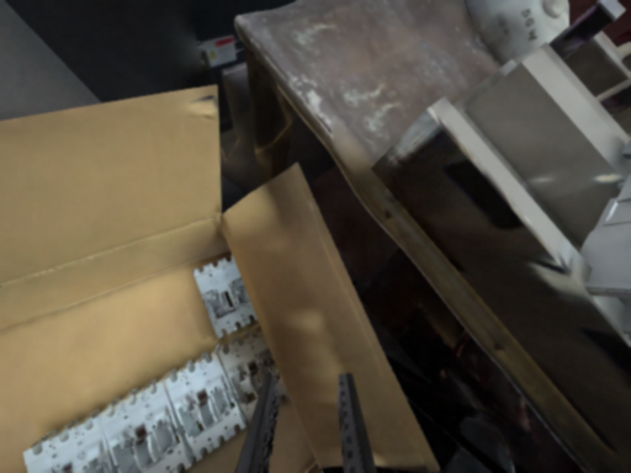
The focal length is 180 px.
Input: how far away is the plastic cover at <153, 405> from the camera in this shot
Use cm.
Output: approx. 26.8 centimeters
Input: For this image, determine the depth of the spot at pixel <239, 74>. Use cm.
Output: approx. 78.1 centimeters
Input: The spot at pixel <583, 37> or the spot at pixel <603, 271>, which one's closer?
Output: the spot at pixel <603, 271>
